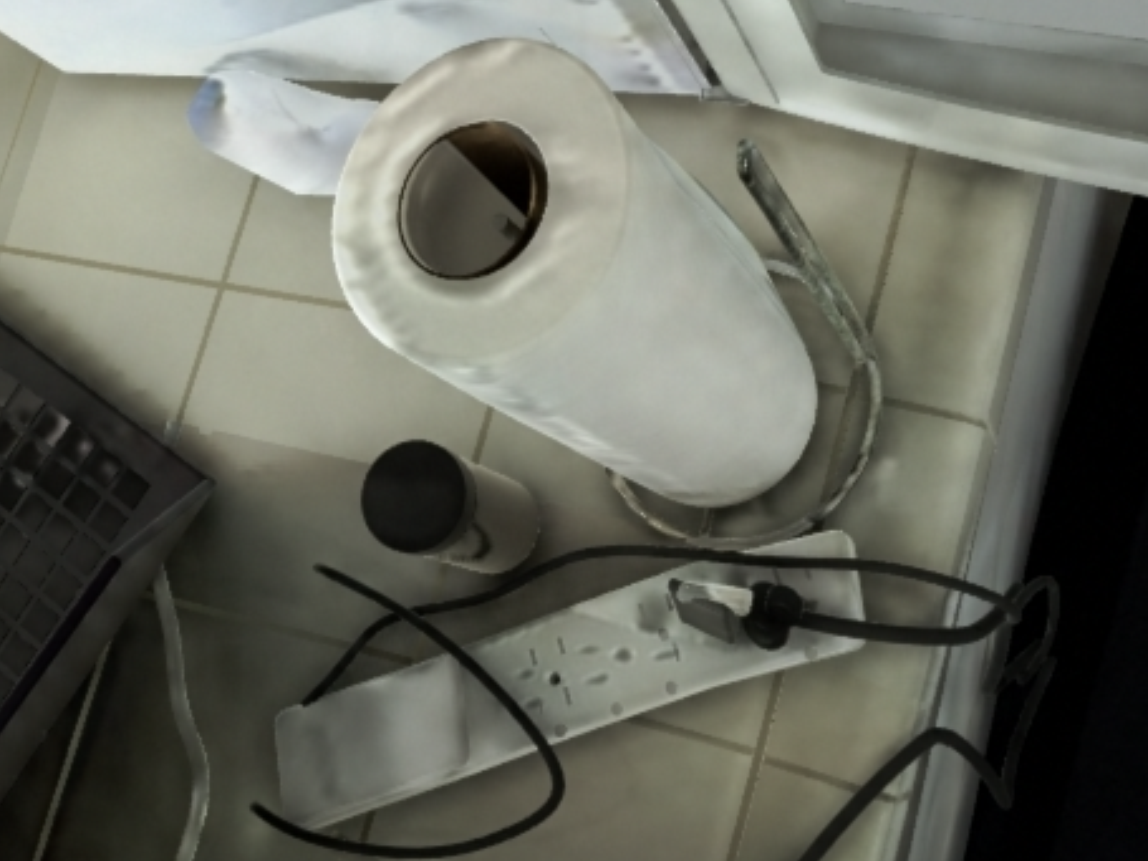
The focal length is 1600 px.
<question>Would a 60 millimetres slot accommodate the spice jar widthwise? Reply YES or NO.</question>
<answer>YES</answer>
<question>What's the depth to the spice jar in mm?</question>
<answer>621 millimetres</answer>
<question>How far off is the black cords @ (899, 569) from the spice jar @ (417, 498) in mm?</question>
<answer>185 millimetres</answer>
